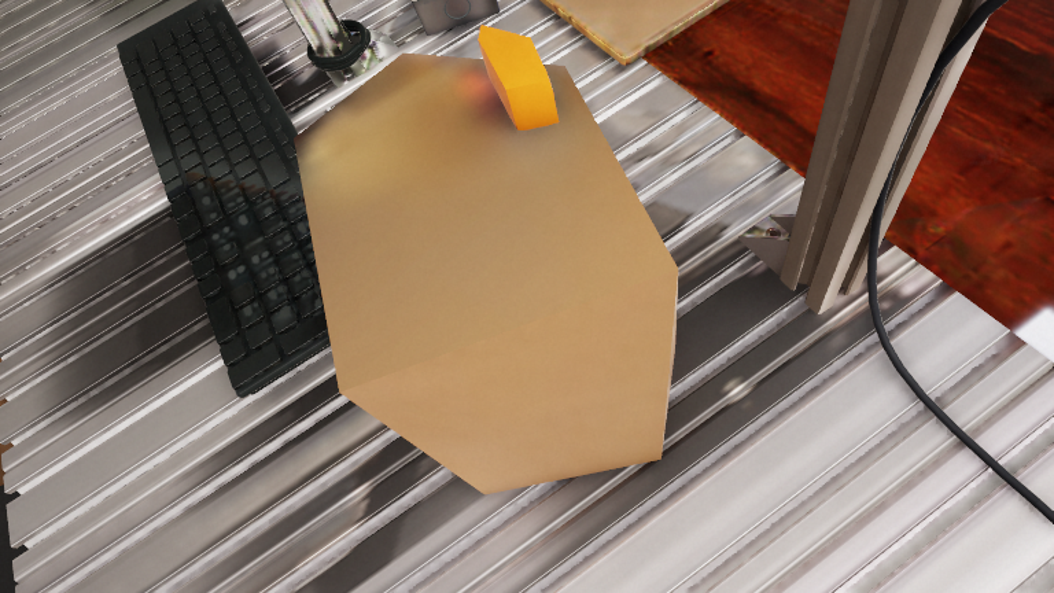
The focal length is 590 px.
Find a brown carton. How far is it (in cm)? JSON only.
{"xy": [523, 275], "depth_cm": 18.6}
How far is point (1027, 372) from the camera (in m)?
0.301
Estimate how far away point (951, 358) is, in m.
0.311
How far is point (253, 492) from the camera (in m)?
0.355
